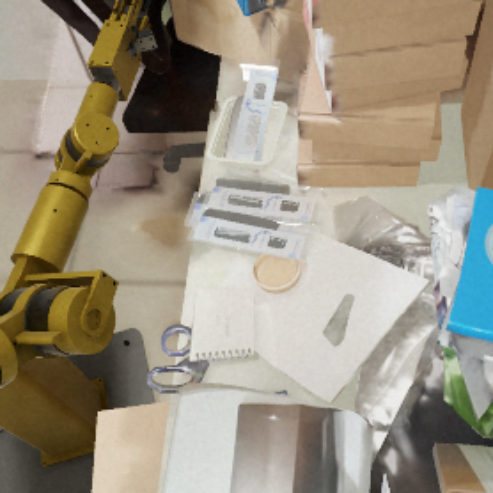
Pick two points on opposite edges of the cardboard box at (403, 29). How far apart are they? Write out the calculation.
Actual size ≈ 21.0 cm
Edge pixels: (321, 50), (478, 10)
Size in the image = √((478 - 321)² + (50 - 10)²) = 162 px
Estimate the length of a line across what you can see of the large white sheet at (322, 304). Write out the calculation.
Actual size ≈ 22.7 cm
Edge pixels: (273, 365), (365, 252)
Size in the image = √((365 - 273)² + (365 - 252)²) = 146 px
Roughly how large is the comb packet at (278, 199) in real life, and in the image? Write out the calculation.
Actual size ≈ 21.7 cm
Edge pixels: (207, 191), (327, 206)
Size in the image = √((327 - 207)² + (206 - 191)²) = 121 px
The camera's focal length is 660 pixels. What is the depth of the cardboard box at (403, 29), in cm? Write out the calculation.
Distance = focal length · actual size / size in the image = 660 · 21.0 / 162 = 85.6 cm
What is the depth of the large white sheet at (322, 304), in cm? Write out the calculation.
Distance = focal length · actual size / size in the image = 660 · 22.7 / 146 = 102.6 cm
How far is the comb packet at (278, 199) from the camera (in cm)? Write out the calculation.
Distance = focal length · actual size / size in the image = 660 · 21.7 / 121 = 118.4 cm
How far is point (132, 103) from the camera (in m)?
1.709
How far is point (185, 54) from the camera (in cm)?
177.1
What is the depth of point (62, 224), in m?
0.832
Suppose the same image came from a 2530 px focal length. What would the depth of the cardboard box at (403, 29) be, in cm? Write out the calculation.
Distance = focal length · actual size / size in the image = 2530 · 21.0 / 162 = 328.0 cm
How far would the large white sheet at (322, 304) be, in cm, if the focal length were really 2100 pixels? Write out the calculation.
Distance = focal length · actual size / size in the image = 2100 · 22.7 / 146 = 326.5 cm
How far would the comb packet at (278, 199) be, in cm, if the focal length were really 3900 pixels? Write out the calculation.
Distance = focal length · actual size / size in the image = 3900 · 21.7 / 121 = 699.4 cm
